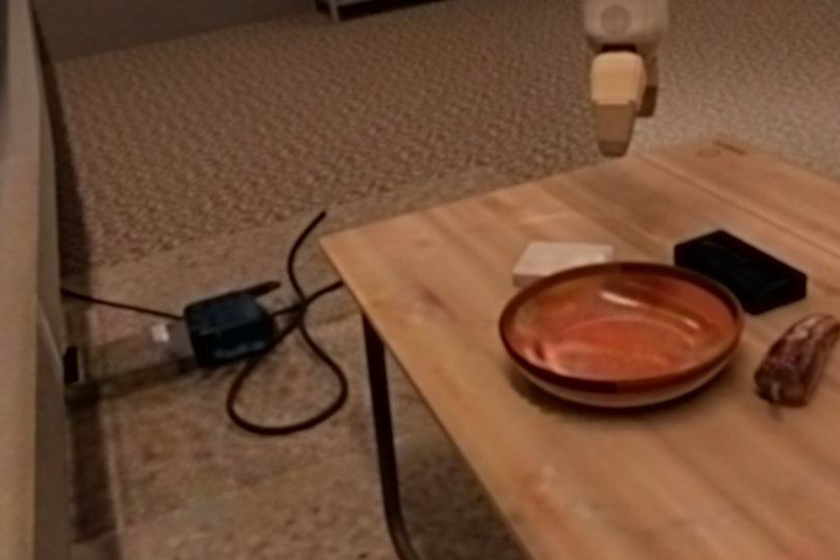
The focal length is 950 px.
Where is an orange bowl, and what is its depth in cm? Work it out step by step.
Location: (603, 342)
Edge pixels: (499, 333), (742, 333)
Size in the image = 742 - 499 = 243 px
True size ≈ 20.4 cm
Distance from the camera = focal length × true size / size in the image = 950 × 20.4 / 243 = 79.8 cm
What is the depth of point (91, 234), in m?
2.509
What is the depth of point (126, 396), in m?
1.755
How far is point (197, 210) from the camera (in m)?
2.574
